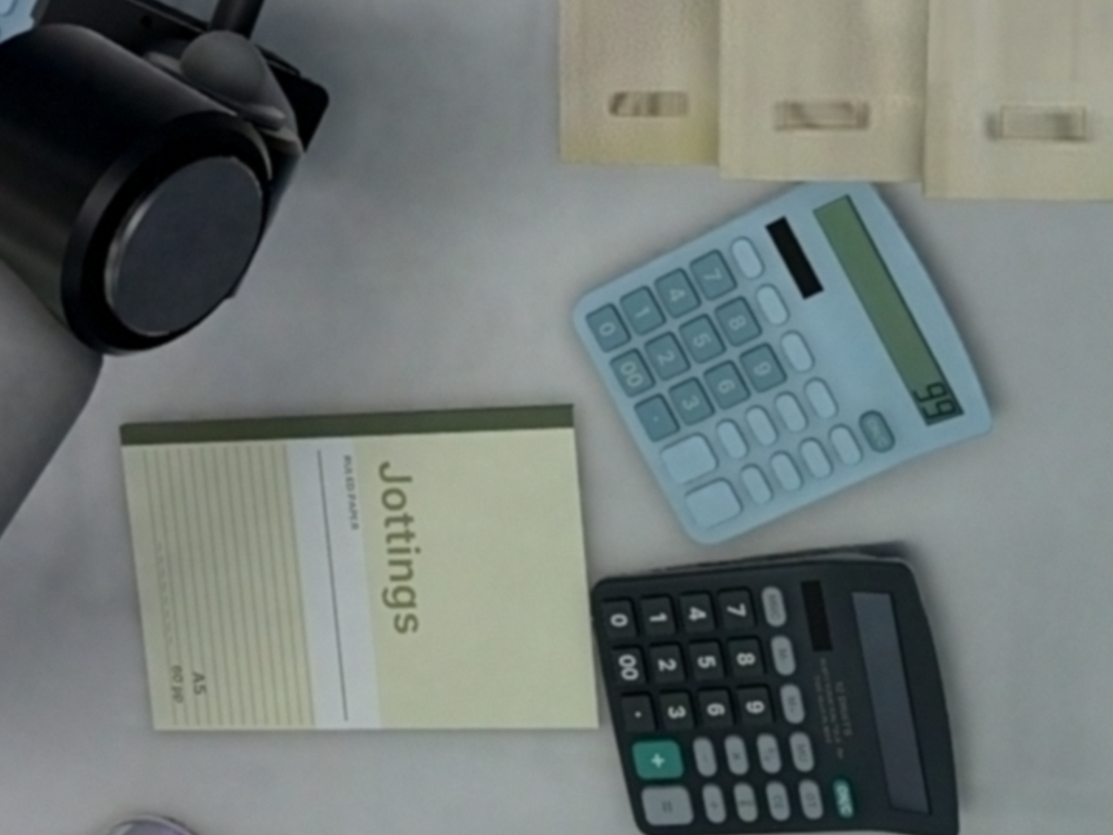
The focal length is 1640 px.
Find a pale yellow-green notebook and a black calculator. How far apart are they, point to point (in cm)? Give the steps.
Pale yellow-green notebook: pixel (362, 599), depth ≈ 73.8 cm
Black calculator: pixel (685, 654), depth ≈ 70.5 cm
Difference across the image ≈ 14.5 cm
Depth difference = 73.8 - 70.5 = 3.3 cm
Straight-line distance = √(difference across the image² + depth difference²) = √(14.5² + 3.3²) = 14.9 cm
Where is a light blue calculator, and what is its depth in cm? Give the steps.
Position in the image: (812, 288)
Edge pixels: (715, 226), (846, 488)
Size in the image = √((846 - 715)² + (488 - 226)²) = 293 px
True size ≈ 12.1 cm
Depth = focal length × true size / size in the image = 1640 × 12.1 / 293 = 67.7 cm
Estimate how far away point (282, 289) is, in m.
0.731
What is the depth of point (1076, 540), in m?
0.684
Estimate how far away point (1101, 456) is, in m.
0.677
